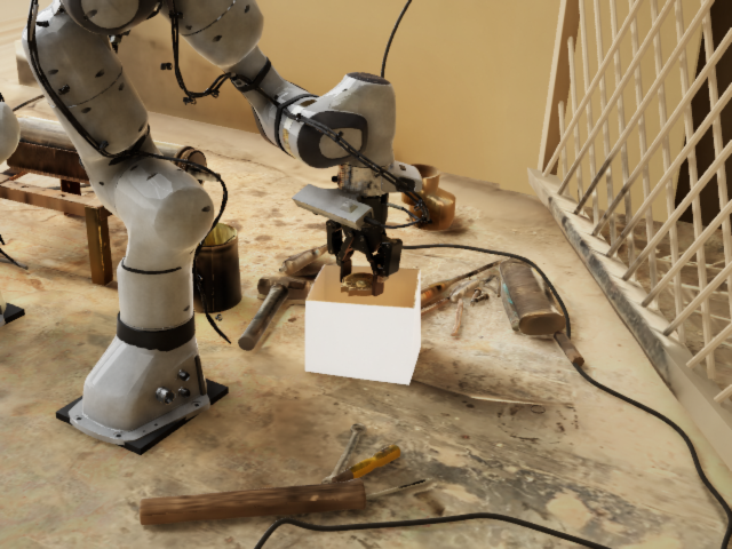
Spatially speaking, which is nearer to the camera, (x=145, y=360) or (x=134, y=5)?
(x=134, y=5)

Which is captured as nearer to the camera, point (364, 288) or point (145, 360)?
point (145, 360)

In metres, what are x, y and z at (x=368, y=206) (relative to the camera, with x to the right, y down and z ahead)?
(0.004, -0.101, 1.583)

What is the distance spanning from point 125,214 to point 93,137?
12.7 cm

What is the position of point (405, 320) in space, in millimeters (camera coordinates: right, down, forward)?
(62, 73, 1685)

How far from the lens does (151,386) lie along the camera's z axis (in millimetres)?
1577

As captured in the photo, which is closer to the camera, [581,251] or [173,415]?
[173,415]

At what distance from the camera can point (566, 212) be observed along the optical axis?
2131 mm

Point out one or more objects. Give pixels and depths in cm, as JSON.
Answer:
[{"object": "rusty metal stand", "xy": [30, 161], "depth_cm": 207.2}, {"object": "thick dark brown block", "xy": [531, 309], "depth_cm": 190.2}, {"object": "round vaned cap", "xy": [363, 288], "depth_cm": 173.2}, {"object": "yellow tool handle", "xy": [364, 467], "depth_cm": 151.0}, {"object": "metal grille", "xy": [593, 254], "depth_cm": 195.3}, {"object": "grey combination spanner", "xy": [347, 453], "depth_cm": 155.4}]

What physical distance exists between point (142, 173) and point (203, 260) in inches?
16.58

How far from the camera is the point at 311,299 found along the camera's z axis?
5.736 ft

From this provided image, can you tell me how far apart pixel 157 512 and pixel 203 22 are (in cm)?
63.9

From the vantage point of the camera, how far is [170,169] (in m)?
1.484

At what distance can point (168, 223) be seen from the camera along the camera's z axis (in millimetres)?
1444

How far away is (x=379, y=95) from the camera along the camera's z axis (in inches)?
62.02

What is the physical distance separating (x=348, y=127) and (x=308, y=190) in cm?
14.2

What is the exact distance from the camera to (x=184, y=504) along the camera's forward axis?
4.614 feet

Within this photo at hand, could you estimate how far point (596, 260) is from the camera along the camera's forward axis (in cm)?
193.4
